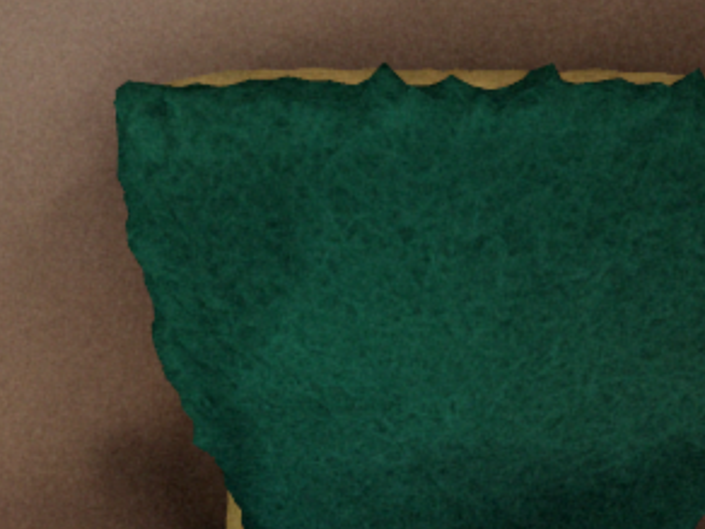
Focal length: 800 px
camera to point column 500, row 129 distance pls
Measure in millimetres. Answer: In camera coordinates, point column 500, row 129 has a depth of 65 millimetres.
Report the point-to-point distance between point column 189, row 276 and point column 500, row 129. Measure in millimetres. Answer: From point column 189, row 276 to point column 500, row 129 it is 30 millimetres.
What's the camera's distance to point column 189, row 276? Measure in millimetres. Answer: Measured from the camera, point column 189, row 276 is 71 millimetres away.
If I'm looking through this camera, how far away is point column 621, row 172? Measure in millimetres. Answer: The photo places point column 621, row 172 at a depth of 66 millimetres.
Estimate how far from the lens point column 348, row 515 is. Measure in millimetres. Answer: Seen from the camera, point column 348, row 515 lies at a depth of 90 millimetres.
How far are point column 172, row 158 and point column 616, row 276 from each other? Measure in millimetres. Answer: Going straight from point column 172, row 158 to point column 616, row 276 covers 39 millimetres.
In this picture, how far from the camera is point column 604, row 324? Measure in millimetres. Answer: Seen from the camera, point column 604, row 324 lies at a depth of 72 millimetres.
how far point column 604, row 324 from point column 621, row 172
Measure in millimetres. Answer: Straight-line distance, point column 604, row 324 to point column 621, row 172: 14 millimetres.
